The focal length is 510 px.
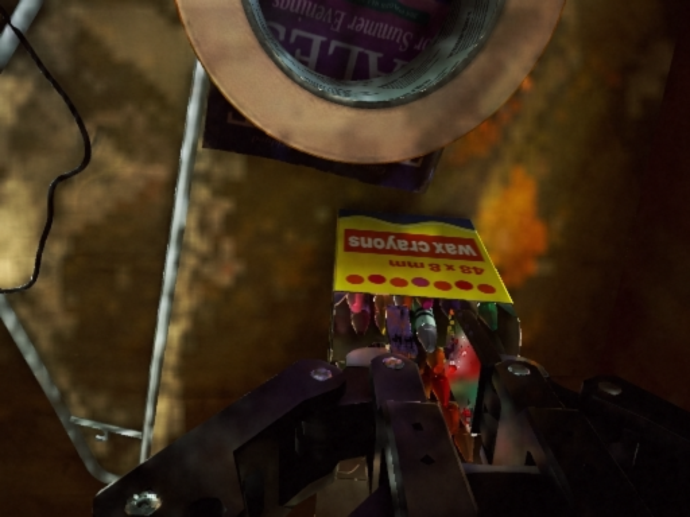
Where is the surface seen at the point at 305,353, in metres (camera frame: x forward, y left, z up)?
(0.320, 0.025, -0.060)

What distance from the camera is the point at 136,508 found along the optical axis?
7.5 centimetres

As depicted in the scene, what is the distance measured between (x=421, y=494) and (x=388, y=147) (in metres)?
0.122

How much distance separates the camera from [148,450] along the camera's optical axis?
1.165ft

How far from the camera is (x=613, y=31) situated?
231 millimetres

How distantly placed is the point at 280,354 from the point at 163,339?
72 millimetres

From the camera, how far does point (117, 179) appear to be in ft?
0.879

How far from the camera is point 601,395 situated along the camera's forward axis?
113 mm

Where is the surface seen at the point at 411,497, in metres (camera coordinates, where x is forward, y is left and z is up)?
(0.074, -0.010, -0.035)

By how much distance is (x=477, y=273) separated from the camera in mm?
220

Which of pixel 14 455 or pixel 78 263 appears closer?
pixel 78 263

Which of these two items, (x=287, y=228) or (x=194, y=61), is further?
(x=287, y=228)

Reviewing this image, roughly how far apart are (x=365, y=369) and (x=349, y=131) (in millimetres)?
82

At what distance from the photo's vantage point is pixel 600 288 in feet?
0.966

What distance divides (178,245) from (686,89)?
0.257 meters

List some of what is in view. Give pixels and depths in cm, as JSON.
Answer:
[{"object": "green crayon", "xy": [489, 313], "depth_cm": 19.9}, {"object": "grey crayon", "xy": [427, 339], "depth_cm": 19.2}, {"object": "white hanger", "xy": [194, 98], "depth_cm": 24.0}, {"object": "tape roll", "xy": [258, 67], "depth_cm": 15.9}]

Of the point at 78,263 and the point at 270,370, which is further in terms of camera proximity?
the point at 270,370

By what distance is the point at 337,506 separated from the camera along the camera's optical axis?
18.3cm
